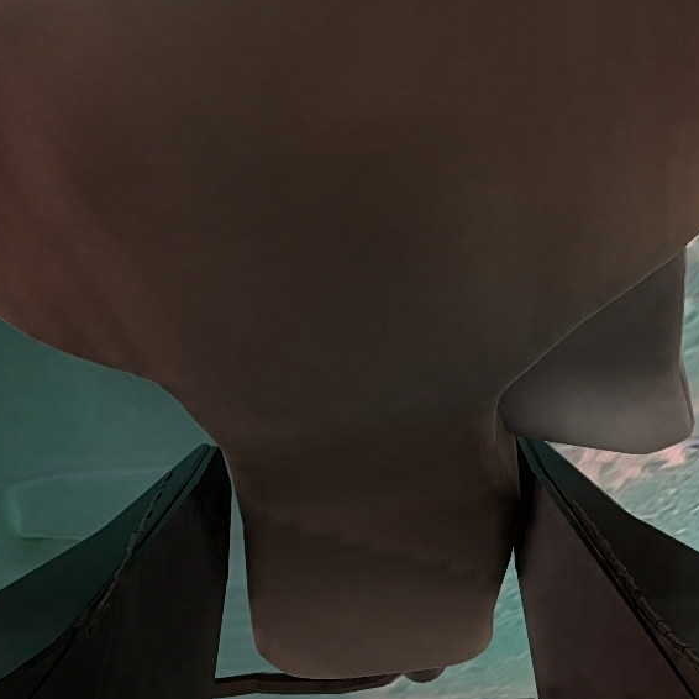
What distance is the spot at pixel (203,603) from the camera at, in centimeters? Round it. 13
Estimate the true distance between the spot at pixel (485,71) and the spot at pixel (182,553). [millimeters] 68
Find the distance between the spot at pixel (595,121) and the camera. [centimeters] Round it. 8
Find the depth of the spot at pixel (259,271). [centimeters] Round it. 9
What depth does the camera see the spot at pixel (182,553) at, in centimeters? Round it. 12
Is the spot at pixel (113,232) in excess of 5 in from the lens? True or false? false
